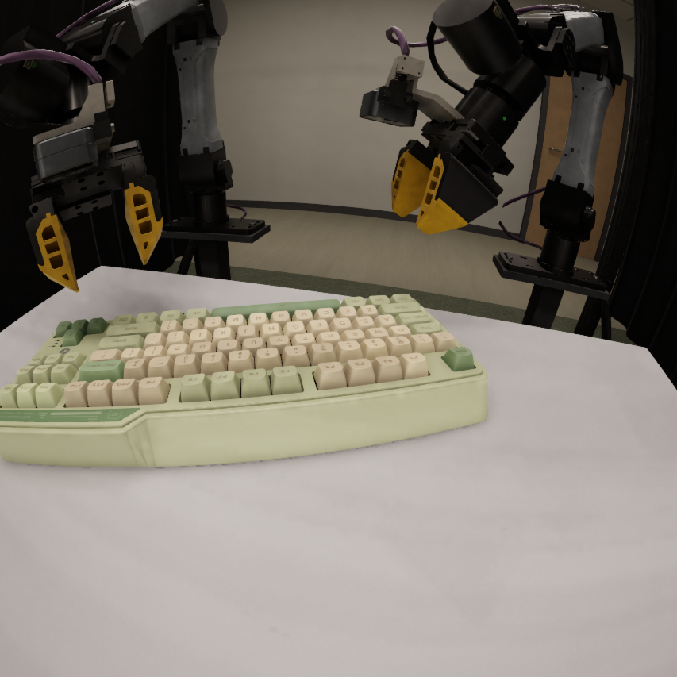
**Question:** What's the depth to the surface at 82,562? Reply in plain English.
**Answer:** Around 11.9 centimeters.

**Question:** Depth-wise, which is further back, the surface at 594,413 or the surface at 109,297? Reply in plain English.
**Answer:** The surface at 109,297, by depth.

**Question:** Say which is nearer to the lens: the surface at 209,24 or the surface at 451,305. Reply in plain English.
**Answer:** The surface at 209,24 is closer.

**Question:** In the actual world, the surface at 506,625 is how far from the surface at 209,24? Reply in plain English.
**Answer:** They're about 68.6 centimeters apart.

